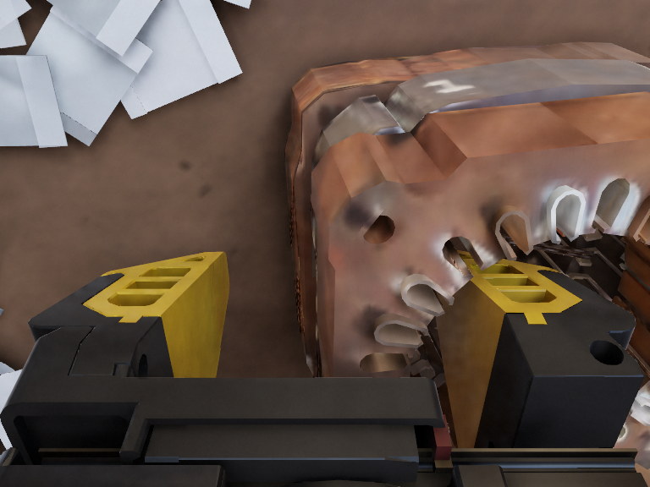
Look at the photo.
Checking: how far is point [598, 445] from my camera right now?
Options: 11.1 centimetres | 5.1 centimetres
11.1 centimetres
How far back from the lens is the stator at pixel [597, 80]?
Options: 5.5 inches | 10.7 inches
5.5 inches
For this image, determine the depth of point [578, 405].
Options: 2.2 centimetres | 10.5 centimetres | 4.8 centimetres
10.5 centimetres
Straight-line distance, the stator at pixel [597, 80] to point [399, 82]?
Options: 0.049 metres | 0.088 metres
0.049 metres
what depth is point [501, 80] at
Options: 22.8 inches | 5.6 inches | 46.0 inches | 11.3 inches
5.6 inches
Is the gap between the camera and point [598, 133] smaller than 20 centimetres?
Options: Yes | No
Yes
